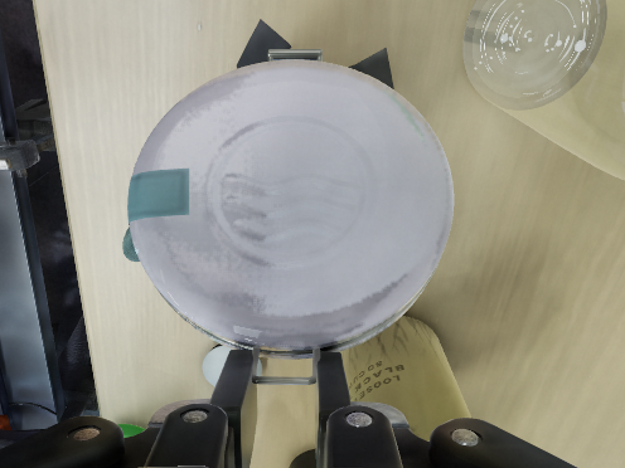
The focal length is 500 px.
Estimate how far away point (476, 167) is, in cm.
34.9
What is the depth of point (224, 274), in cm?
13.2
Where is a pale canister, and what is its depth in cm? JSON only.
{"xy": [319, 252], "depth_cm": 13.4}
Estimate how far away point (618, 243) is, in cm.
38.1
